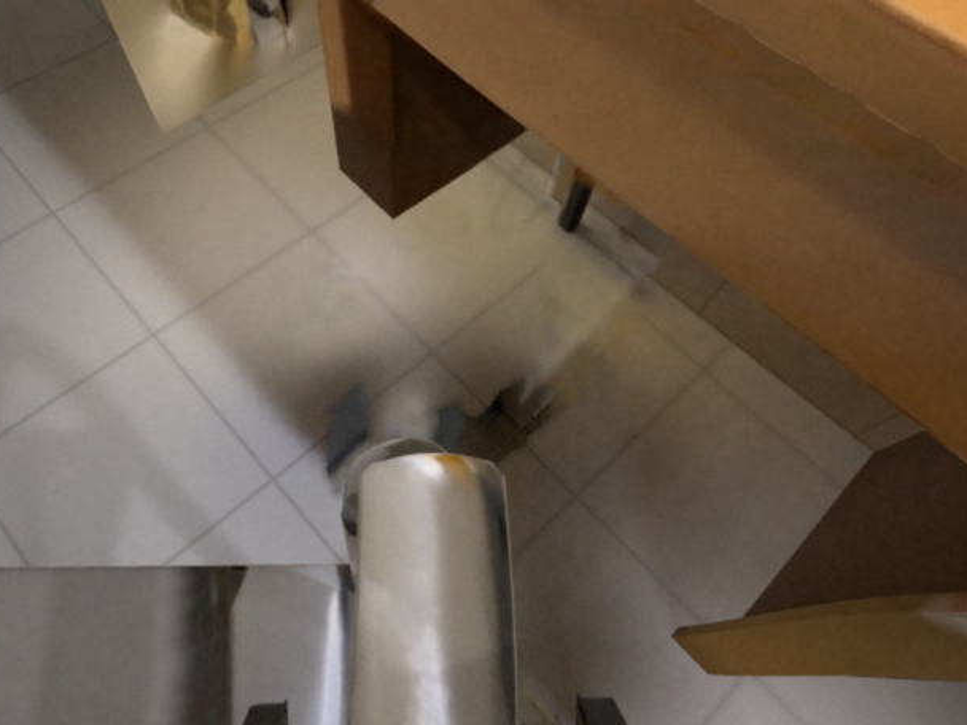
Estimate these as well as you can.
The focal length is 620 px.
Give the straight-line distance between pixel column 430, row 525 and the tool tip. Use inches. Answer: 2.0 inches
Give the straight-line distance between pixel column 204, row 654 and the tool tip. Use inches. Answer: 9.8 inches
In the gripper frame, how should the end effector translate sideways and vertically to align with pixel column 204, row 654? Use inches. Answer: 4.8 inches left; 4.2 inches down
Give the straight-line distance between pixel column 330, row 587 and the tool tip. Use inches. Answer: 9.0 inches
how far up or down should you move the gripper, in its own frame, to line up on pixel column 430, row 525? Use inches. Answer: 1.4 inches up
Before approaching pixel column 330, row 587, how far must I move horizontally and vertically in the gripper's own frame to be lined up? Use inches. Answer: 2.0 inches left; 3.1 inches down
